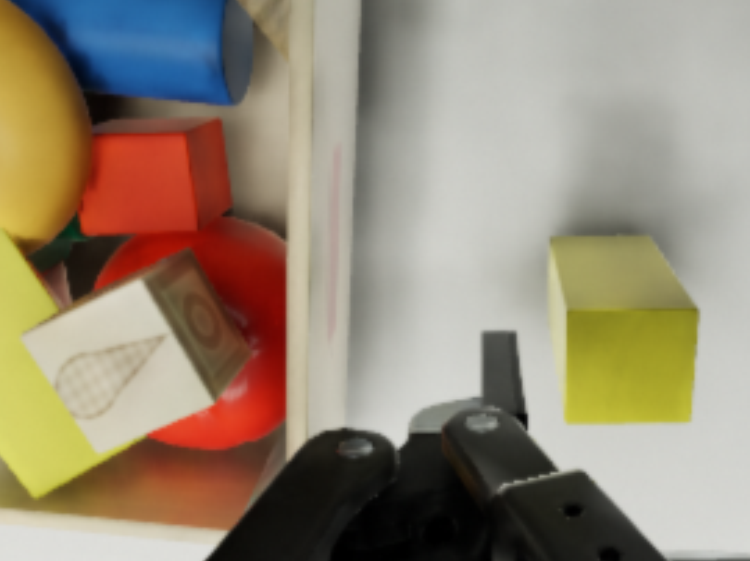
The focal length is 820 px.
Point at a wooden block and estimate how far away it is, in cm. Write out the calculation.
Pixel: (112, 387)
Edges: (61, 400), (224, 305)
Apparent span = √((224 − 61)² + (400 − 305)²) = 189 px
Real span ≈ 4.0 cm
Depth = focal length × real span / apparent span = 820 × 4.0 / 189 = 17.4 cm
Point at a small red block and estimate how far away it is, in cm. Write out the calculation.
Pixel: (159, 156)
Edges: (151, 119), (156, 232)
Apparent span = √((156 − 151)² + (232 − 119)²) = 113 px
Real span ≈ 2.8 cm
Depth = focal length × real span / apparent span = 820 × 2.8 / 113 = 20.3 cm
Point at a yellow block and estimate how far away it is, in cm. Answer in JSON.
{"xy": [620, 292], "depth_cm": 18.5}
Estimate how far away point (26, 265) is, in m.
0.183
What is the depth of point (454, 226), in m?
0.231
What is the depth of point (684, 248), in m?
0.233
